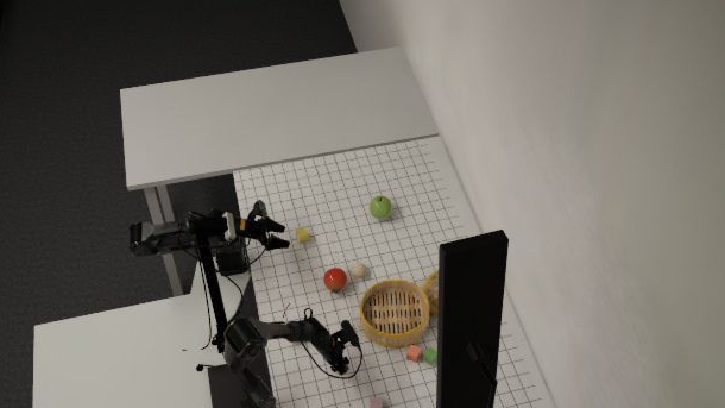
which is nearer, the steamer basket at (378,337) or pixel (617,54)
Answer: Pixel (617,54)
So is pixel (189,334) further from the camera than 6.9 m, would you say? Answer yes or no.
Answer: No
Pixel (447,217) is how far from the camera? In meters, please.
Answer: 3.14 m
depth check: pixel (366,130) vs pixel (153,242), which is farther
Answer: Pixel (366,130)
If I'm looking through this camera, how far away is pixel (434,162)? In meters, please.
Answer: 3.33 m
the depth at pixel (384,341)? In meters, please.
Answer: 2.76 m
